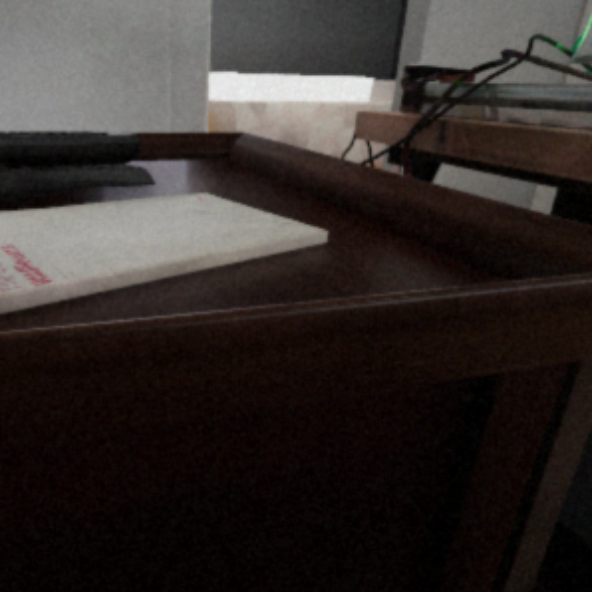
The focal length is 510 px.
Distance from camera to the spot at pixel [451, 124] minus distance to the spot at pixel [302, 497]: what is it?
It's 37.2 cm deeper.

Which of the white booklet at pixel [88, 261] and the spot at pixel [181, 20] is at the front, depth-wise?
That's the white booklet at pixel [88, 261].

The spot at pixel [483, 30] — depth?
Approximately 203.8 cm.

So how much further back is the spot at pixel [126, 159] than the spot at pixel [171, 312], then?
Roughly 21.2 cm farther from the camera.

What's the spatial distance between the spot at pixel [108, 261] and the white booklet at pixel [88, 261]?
That's roughly 0.9 cm.

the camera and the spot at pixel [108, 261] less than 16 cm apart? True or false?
False.

